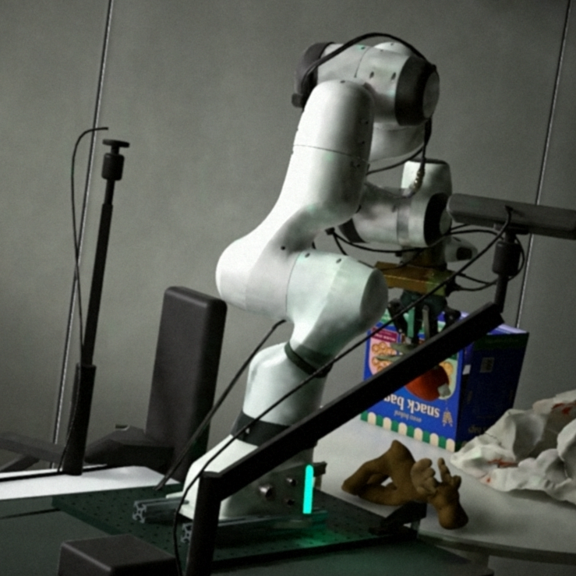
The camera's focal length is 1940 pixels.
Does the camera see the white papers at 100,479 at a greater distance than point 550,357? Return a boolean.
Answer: false
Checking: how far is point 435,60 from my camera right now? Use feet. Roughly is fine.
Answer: 13
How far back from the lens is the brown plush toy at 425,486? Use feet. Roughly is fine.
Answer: 10
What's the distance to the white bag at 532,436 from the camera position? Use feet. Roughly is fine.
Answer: 11
